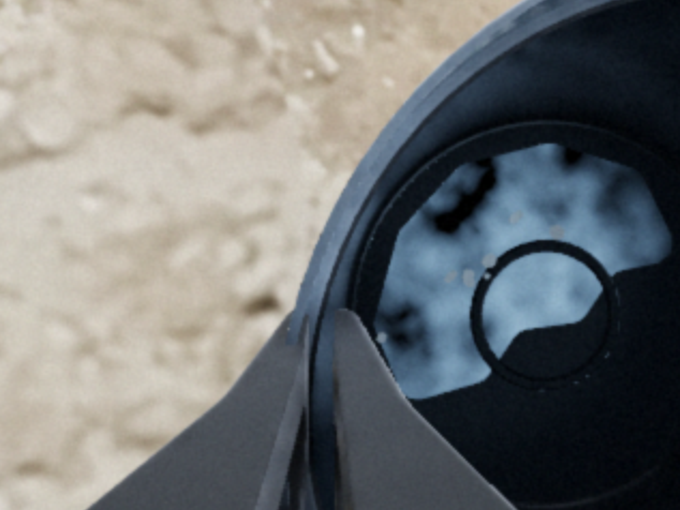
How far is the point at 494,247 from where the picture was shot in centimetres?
19.0

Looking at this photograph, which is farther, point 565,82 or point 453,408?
point 453,408

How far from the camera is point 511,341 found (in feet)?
0.635

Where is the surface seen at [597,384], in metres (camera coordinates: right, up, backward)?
(0.070, -0.035, -0.197)

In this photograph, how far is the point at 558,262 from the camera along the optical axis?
0.192 metres

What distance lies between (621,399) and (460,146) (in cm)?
8.2

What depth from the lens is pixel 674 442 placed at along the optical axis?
201 mm

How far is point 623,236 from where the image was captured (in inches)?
7.59

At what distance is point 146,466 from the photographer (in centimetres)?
6.5

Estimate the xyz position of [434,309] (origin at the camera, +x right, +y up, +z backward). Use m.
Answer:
(0.025, -0.014, -0.191)

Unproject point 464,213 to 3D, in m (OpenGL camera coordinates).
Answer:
(0.033, 0.012, -0.188)

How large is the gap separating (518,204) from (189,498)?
0.481 feet

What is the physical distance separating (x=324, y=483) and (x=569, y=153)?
115 millimetres

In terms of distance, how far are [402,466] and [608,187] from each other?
14.6cm

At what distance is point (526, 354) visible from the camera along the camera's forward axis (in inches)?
7.65

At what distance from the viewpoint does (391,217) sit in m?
0.187

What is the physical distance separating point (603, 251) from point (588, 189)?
0.057 feet

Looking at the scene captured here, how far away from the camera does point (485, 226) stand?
189 mm
